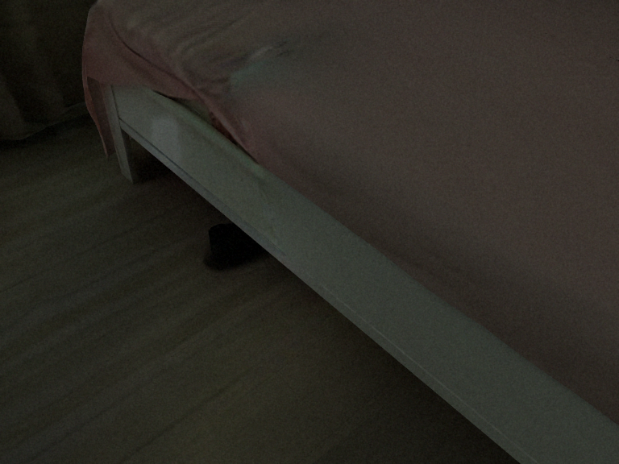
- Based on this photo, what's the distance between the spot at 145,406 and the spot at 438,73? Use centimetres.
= 96.2
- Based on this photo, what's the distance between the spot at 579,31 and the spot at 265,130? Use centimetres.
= 85.7
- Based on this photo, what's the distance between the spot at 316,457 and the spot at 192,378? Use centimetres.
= 33.9
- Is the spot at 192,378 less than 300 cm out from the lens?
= yes
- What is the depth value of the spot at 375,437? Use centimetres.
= 115.6
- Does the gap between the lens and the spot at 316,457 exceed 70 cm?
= yes
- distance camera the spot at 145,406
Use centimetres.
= 118.2
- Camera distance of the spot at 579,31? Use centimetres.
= 131.0
